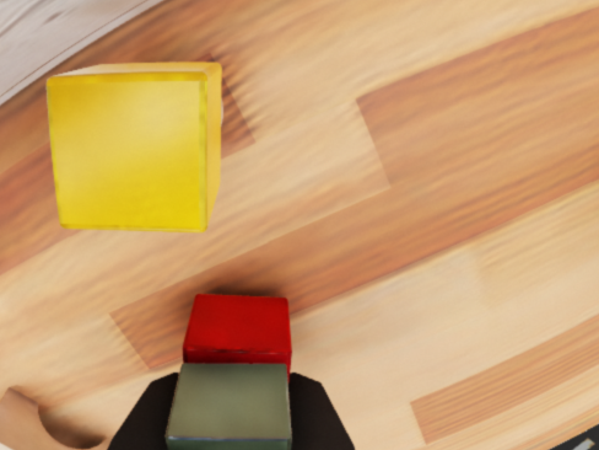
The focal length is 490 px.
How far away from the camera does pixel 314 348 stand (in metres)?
0.172

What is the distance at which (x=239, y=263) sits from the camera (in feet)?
0.515

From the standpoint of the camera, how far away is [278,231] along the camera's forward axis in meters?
0.154

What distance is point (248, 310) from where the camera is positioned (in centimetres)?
14.6

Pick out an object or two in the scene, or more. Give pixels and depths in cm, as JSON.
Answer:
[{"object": "red block", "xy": [270, 336], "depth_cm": 13.4}, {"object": "yellow block", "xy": [128, 126], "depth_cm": 7.9}]

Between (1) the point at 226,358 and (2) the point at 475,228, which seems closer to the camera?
(1) the point at 226,358

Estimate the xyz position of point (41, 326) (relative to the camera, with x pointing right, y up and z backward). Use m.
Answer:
(-0.096, -0.037, -0.161)

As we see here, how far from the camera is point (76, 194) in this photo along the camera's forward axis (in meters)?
0.082

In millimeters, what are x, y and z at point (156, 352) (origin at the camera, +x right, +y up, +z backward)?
(-52, -46, -168)

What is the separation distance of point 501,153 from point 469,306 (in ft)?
0.188

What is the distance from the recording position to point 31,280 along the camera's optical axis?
0.153 m

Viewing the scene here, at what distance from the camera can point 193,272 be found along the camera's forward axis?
0.514 feet

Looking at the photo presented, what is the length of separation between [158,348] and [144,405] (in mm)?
50

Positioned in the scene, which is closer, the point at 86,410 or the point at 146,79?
the point at 146,79

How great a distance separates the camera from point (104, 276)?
0.508 ft

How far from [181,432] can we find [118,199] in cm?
5.6

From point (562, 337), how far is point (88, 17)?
0.201m

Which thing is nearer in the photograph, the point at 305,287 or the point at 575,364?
the point at 305,287
